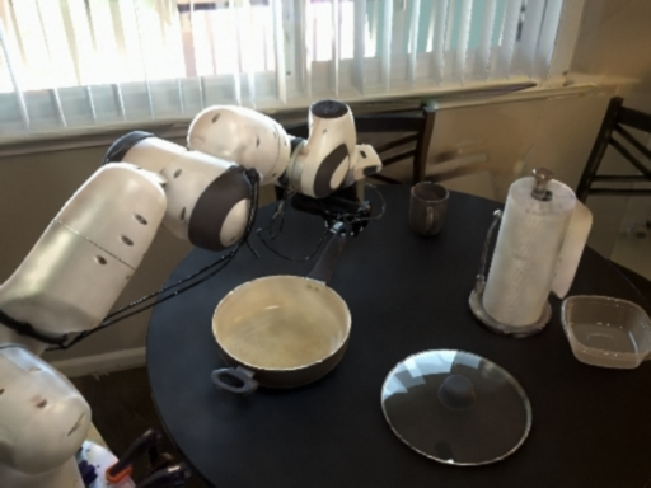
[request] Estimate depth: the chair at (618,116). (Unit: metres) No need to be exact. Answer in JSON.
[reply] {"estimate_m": 2.0}
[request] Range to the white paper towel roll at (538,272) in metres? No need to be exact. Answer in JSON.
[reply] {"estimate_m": 1.3}
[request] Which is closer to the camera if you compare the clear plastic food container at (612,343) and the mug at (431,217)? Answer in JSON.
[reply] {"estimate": "clear plastic food container"}
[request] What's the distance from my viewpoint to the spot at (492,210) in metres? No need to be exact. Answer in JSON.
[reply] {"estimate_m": 1.8}
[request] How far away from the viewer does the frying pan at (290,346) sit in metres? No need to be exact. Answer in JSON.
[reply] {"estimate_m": 1.4}
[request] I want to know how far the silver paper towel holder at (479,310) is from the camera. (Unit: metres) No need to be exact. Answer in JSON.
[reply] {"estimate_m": 1.5}
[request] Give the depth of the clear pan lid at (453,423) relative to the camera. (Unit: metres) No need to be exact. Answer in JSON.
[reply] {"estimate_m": 1.2}
